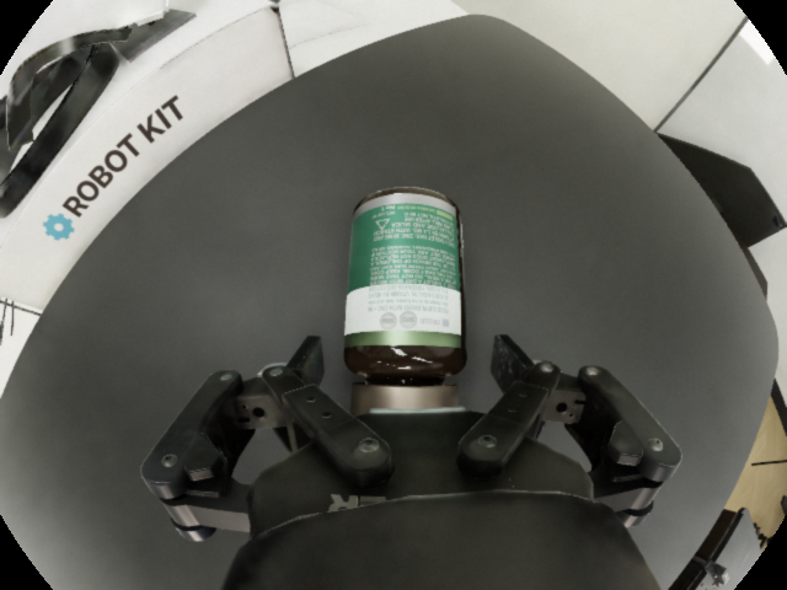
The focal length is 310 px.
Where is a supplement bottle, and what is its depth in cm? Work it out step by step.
Pixel: (400, 225)
Opposite edges: (348, 286), (464, 286)
Apparent size = 464 - 348 = 116 px
Physical size ≈ 5.7 cm
Depth = focal length * physical size / apparent size = 310 * 5.7 / 116 = 15.2 cm
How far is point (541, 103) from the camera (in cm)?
25.5
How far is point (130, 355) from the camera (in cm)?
18.4
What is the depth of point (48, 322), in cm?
18.6
